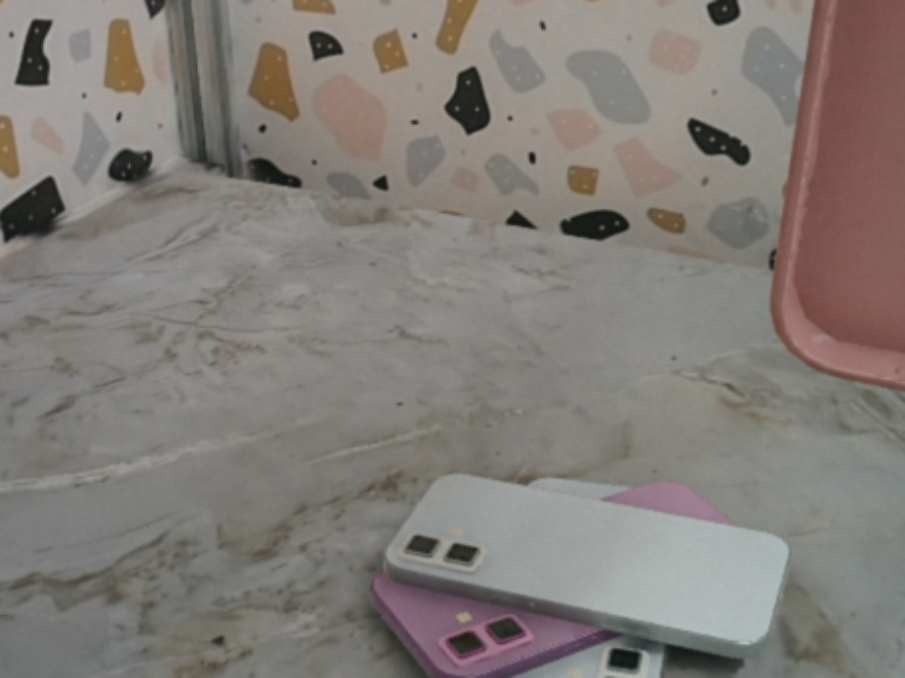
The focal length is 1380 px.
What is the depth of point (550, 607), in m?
0.50
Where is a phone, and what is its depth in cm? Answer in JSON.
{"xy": [483, 540], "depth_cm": 53.5}
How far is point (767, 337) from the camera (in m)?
0.73
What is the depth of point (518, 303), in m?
0.77
